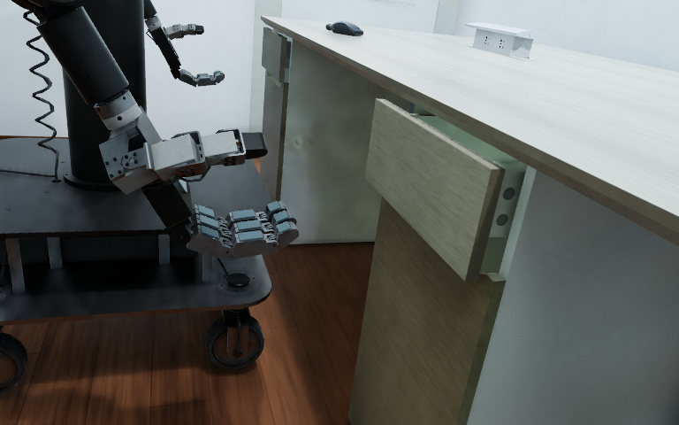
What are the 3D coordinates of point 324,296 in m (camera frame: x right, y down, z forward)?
(-0.044, 0.251, 1.566)

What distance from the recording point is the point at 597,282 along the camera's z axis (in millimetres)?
642

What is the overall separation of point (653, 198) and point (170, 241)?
1021 mm

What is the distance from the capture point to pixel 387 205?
869mm

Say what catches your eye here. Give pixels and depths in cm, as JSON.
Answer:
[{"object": "desk drawer", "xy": [275, 40], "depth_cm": 164.4}, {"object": "computer mouse", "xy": [339, 27], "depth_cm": 145.4}]

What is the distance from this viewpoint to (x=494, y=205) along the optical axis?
0.55 m

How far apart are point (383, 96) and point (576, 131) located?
119.5cm

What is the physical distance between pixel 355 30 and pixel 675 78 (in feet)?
2.84

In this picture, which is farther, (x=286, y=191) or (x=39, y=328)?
(x=286, y=191)

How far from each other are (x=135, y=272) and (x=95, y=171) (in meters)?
0.23

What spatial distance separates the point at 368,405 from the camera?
0.97m

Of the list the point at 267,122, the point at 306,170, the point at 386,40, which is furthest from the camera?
the point at 267,122

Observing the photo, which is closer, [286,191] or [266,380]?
[266,380]

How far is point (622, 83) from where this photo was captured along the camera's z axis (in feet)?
3.63

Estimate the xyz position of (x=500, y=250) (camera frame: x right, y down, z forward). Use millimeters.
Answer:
(303, 71, 980)

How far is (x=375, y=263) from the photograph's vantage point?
0.93 m

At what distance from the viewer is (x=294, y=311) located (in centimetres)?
147.6

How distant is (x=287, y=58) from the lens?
1.61 m
